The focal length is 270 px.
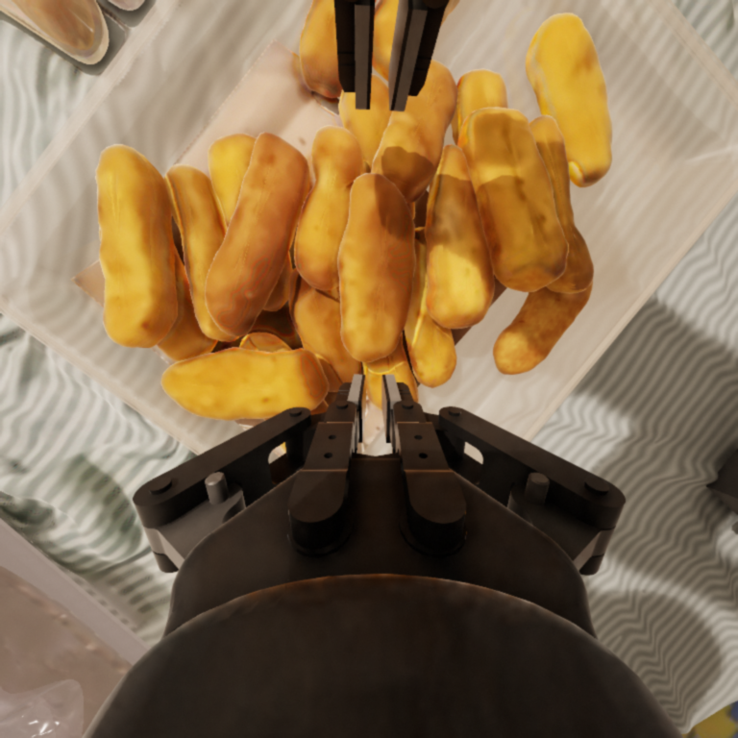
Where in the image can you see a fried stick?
(368, 338)

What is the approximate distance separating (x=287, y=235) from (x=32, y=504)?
0.28 metres

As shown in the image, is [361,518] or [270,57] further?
[270,57]

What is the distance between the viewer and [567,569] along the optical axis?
0.05 m

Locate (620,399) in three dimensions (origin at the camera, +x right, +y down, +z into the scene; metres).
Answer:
(0.228, 0.027, 0.250)

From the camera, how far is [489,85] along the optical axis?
193 mm

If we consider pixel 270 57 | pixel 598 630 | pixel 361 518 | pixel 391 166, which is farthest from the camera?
pixel 598 630

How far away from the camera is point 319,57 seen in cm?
18.1

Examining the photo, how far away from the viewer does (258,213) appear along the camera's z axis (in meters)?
0.16

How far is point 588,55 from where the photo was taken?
0.20m

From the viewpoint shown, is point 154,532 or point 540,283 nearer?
point 154,532

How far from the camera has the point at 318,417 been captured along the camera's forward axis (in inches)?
4.64

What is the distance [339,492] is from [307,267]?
0.14 meters

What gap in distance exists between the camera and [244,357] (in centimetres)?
17.6

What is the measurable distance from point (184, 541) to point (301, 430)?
0.156 ft

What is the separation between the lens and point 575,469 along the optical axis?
0.08 meters

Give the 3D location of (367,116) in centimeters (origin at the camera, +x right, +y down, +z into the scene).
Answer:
(-0.1, -17.0, 18.5)

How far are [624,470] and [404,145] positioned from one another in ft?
1.07
